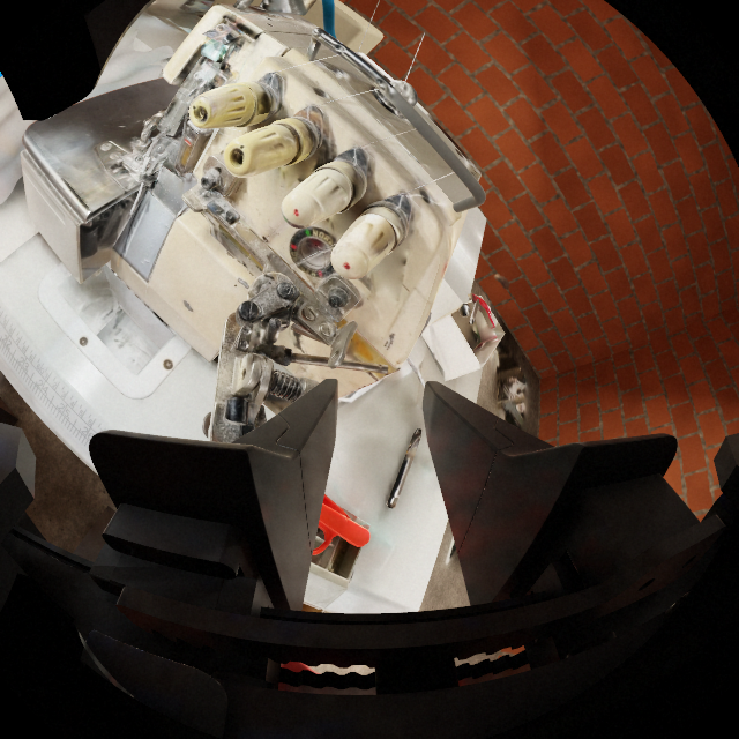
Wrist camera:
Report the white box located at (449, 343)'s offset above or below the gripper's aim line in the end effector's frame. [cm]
You'd move 9.4 cm down.
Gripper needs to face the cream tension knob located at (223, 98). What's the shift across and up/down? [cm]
Approximately 5.8 cm left and 11.1 cm up.
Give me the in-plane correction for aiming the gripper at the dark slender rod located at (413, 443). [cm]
Shift 5.1 cm right and 17.2 cm down.
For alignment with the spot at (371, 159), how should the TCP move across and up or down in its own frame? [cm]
The gripper should go 0.2 cm left and 8.6 cm up.
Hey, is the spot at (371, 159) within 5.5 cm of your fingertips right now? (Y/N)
N
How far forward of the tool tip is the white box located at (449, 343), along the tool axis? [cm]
Estimated 29.6 cm.
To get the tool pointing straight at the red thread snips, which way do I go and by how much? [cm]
About 3.3 cm left and 16.1 cm down.
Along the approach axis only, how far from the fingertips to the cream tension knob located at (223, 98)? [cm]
2.4 cm along the approach axis.
